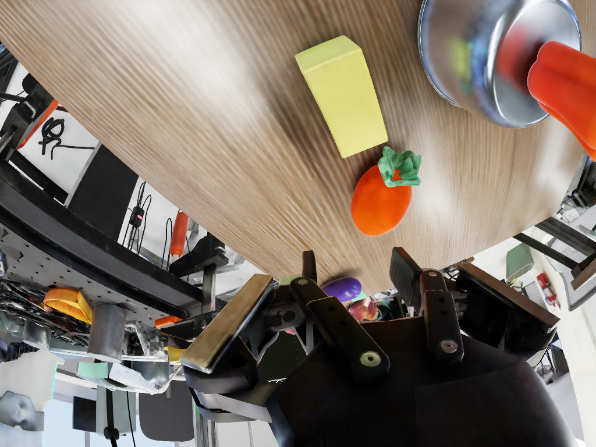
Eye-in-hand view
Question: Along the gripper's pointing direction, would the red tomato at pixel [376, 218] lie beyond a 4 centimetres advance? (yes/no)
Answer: No

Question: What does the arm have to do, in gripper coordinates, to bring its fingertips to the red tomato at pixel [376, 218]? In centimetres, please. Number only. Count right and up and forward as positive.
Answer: [+1.9, +2.2, +1.8]

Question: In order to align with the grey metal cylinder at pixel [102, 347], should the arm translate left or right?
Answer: left

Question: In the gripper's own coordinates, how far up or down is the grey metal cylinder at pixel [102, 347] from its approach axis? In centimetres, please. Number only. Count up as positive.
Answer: -11.9

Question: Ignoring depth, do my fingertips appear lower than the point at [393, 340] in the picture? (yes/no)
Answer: No

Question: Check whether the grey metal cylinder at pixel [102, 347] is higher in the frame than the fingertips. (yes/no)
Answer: No

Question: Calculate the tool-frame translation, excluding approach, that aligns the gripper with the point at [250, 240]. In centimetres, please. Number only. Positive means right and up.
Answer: [-8.0, -1.8]

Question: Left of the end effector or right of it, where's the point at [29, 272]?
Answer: left

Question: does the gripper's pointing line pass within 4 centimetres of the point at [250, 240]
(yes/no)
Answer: No

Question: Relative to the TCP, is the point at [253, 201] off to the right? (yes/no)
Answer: No

